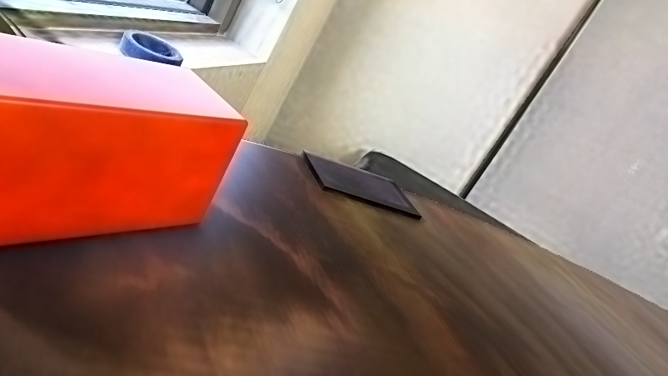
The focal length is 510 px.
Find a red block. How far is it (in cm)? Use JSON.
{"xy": [75, 117], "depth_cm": 8.8}
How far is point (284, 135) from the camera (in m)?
1.58
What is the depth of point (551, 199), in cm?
133.7
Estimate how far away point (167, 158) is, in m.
0.11
